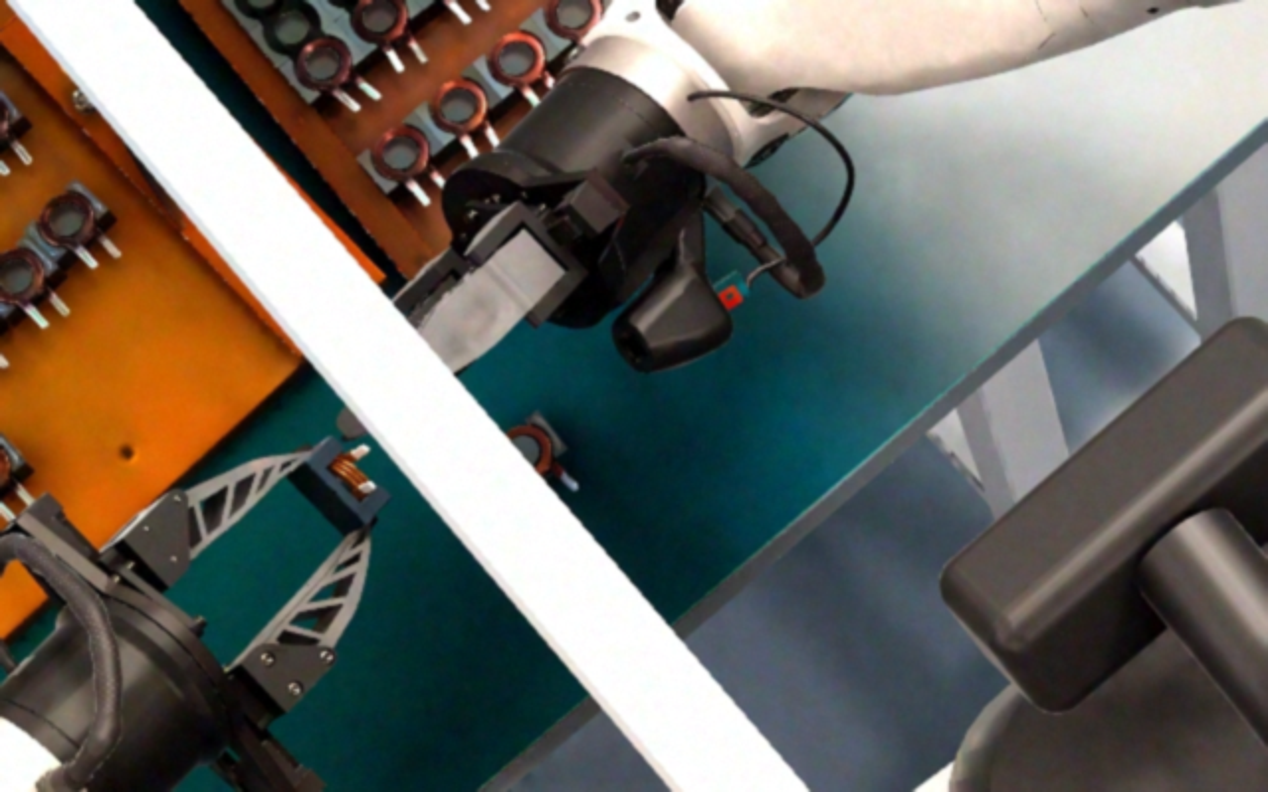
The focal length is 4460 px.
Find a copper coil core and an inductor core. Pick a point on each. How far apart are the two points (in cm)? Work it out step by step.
Copper coil core: pixel (351, 509), depth ≈ 165.5 cm
Inductor core: pixel (36, 276), depth ≈ 194.8 cm
Difference across the image ≈ 18.3 cm
Depth difference = 194.8 − 165.5 = 29.3 cm
Total distance = √(difference across the image² + depth difference²) = √(18.3² + 29.3²) = 34.5 cm
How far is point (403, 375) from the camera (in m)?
1.08
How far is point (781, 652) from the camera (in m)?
2.65
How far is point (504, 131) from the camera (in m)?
1.95
